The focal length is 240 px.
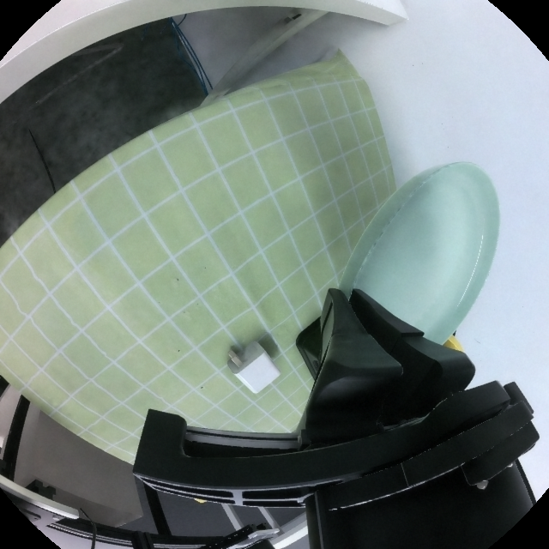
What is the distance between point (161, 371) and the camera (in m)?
0.228

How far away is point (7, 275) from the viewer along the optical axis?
118 mm

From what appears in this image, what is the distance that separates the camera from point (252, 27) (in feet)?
1.104

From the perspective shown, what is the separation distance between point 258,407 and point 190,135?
14.19 inches

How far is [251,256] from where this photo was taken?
0.810 ft

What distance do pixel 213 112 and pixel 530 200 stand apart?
16.17 inches

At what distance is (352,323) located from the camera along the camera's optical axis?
8.5cm

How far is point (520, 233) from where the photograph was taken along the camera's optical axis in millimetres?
219

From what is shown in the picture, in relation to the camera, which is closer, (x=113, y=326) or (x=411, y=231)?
(x=411, y=231)

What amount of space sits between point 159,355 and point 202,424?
136 millimetres

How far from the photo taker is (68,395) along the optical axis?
0.171m

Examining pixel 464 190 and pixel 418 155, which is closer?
pixel 464 190

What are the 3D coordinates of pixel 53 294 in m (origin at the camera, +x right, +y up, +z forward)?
(-0.199, -0.018, 0.150)

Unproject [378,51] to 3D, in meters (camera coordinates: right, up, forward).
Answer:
(0.159, 0.339, 0.227)

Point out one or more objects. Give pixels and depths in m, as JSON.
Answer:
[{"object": "white block", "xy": [256, 359], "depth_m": 0.254}]

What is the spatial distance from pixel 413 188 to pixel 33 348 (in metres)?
0.330

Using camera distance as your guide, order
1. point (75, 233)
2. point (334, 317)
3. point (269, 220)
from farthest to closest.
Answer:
point (269, 220) → point (75, 233) → point (334, 317)

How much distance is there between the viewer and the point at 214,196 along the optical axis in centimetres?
20.8
